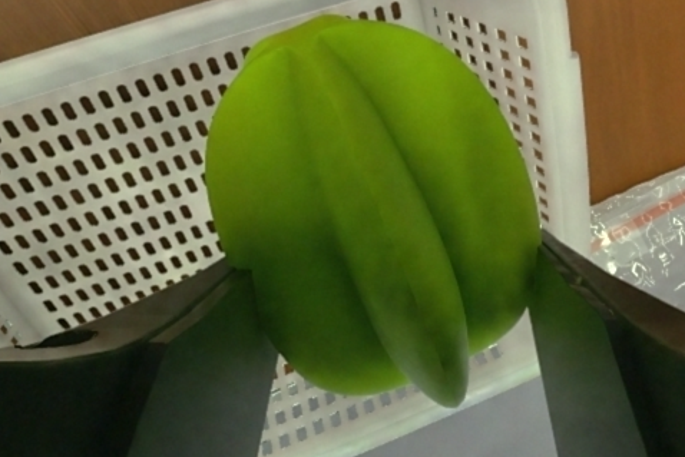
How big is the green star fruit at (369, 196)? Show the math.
True span ≈ 8.3 cm
Opposite edges: (301, 23), (454, 408)
Span in the image = √((454 − 301)² + (408 − 23)²) = 414 px
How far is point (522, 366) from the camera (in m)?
0.34
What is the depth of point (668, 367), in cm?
7.2
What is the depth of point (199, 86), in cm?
30.7
